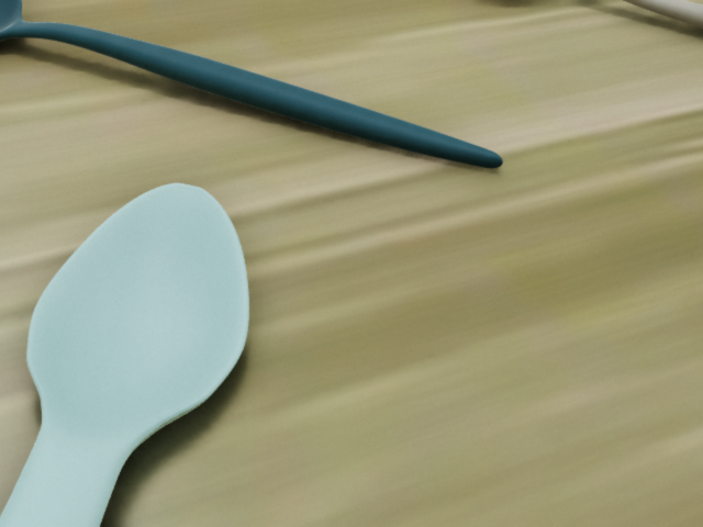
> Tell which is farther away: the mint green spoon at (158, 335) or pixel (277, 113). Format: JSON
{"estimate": "pixel (277, 113)"}
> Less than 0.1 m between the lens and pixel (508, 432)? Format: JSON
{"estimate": false}
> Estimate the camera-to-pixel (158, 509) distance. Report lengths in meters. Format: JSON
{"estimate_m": 0.140}
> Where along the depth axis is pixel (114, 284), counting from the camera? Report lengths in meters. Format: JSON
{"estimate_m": 0.168}
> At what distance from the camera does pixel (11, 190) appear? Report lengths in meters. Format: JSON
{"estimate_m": 0.201}
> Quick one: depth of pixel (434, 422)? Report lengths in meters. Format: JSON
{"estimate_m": 0.157}
